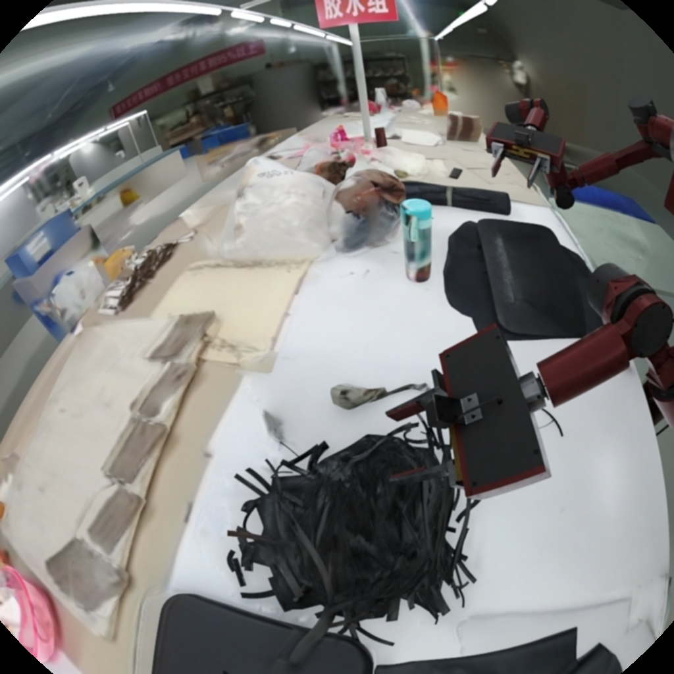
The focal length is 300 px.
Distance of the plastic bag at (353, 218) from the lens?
About 81.7cm from the camera.
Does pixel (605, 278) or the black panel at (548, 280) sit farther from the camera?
That's the black panel at (548, 280).
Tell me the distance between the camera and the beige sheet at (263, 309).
The depth is 78.1cm.
